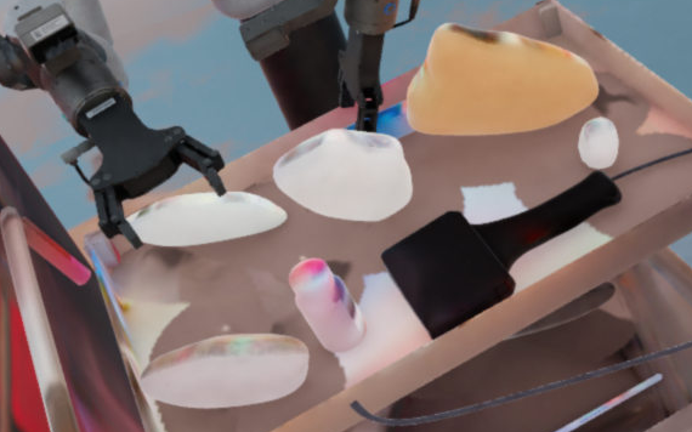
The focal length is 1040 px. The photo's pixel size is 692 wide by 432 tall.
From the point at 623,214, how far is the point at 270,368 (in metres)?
0.387

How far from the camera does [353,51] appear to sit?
44.61 inches

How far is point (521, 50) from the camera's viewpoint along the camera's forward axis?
3.416 feet

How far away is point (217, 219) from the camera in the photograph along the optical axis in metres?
1.134

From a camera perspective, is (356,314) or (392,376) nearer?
(392,376)

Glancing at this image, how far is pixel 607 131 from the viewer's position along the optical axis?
1.064m

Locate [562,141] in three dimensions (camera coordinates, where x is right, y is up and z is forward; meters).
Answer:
(0.241, 0.083, 1.143)

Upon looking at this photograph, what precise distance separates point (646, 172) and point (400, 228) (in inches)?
10.55

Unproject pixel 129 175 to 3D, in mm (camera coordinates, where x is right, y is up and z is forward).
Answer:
(-179, 34, 877)

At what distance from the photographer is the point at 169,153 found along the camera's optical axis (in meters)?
0.886

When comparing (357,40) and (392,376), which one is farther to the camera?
(357,40)

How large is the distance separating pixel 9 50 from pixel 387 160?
14.56 inches

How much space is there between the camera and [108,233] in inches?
33.94

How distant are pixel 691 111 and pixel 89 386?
751mm

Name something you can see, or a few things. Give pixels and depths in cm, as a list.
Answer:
- thin dark cable [459, 411]: 79.4 cm

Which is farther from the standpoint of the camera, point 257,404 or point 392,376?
point 257,404

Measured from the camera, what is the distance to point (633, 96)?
115.9 cm

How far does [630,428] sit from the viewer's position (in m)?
1.209
